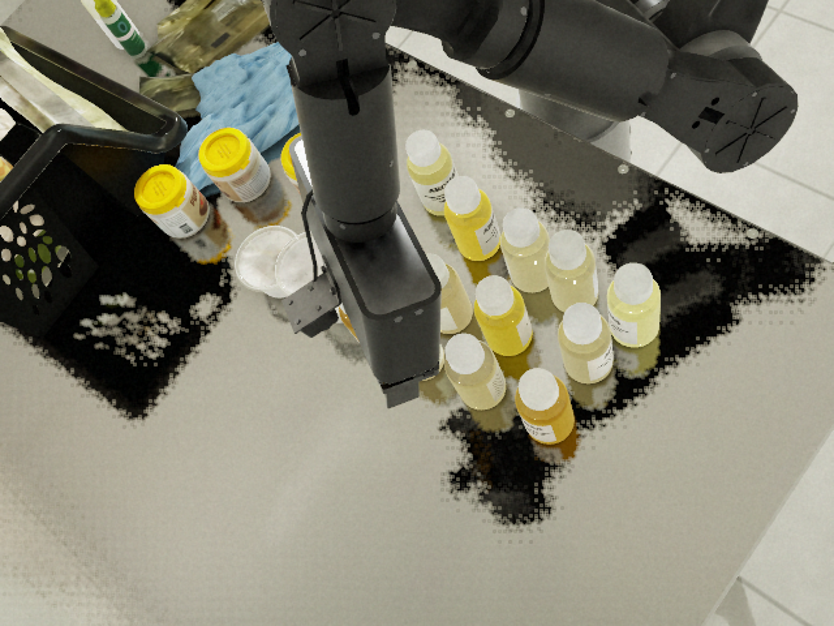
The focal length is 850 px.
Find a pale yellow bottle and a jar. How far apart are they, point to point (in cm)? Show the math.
Pale yellow bottle: pixel (588, 365), depth ≈ 69.1 cm
Jar: pixel (252, 178), depth ≈ 87.4 cm
Difference across the image ≈ 36.0 cm
Depth difference = 87.4 − 69.1 = 18.3 cm
Distance = √(difference across the image² + depth difference²) = √(36.0² + 18.3²) = 40.4 cm
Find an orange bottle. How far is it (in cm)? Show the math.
Position in the image: (538, 427)
Opposite edges: (522, 420), (570, 404)
Apparent size = √((570 − 522)² + (420 − 404)²) = 51 px
True size ≈ 3.9 cm
Depth = focal length × true size / apparent size = 850 × 3.9 / 51 = 65.0 cm
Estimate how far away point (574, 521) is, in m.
0.693
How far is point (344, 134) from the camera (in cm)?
40.1
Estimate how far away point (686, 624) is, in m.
0.644
